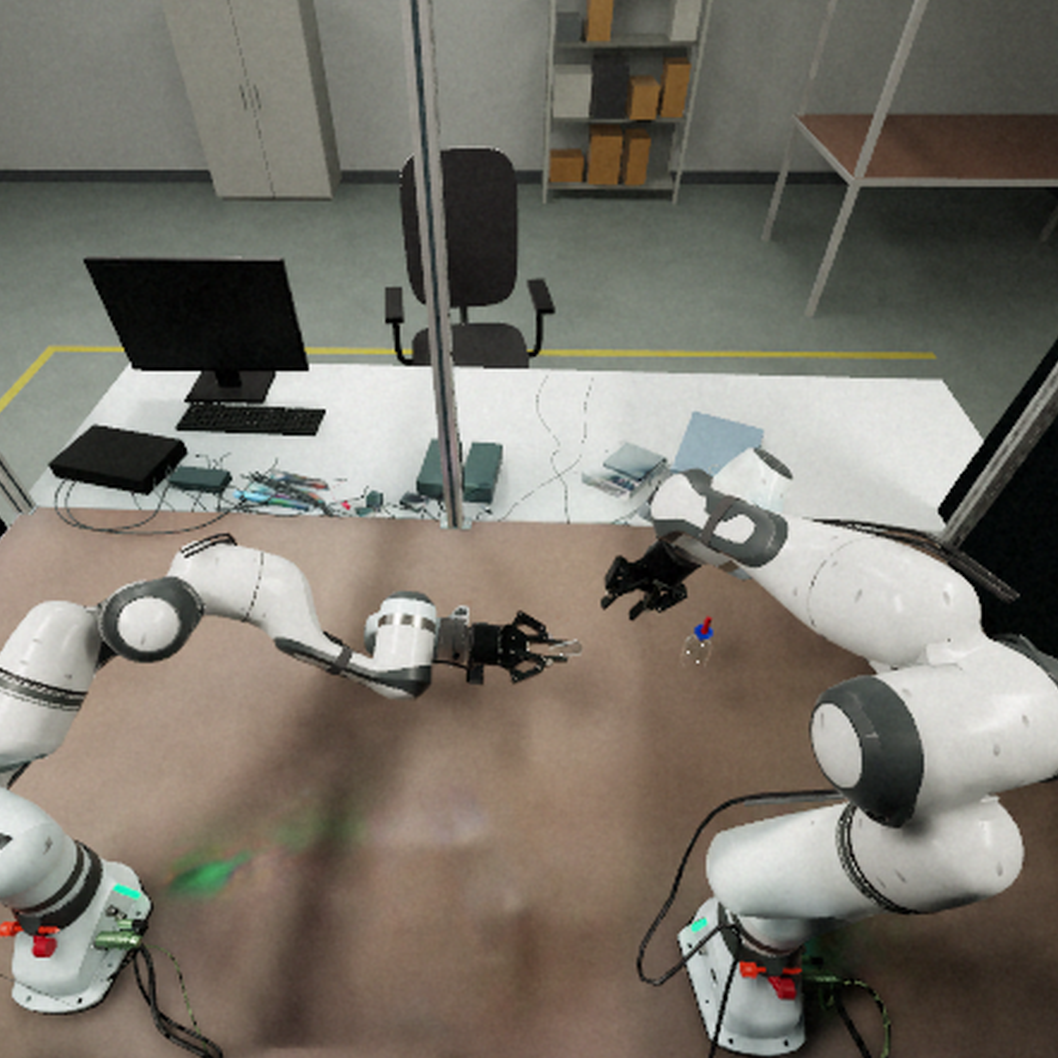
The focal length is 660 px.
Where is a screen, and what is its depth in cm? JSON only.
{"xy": [166, 319], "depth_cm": 193.7}
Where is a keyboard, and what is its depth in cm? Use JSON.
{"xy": [211, 417], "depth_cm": 201.3}
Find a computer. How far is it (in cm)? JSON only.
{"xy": [116, 458], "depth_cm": 183.2}
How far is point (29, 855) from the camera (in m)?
0.79
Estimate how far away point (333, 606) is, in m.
1.54
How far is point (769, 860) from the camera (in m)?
0.74
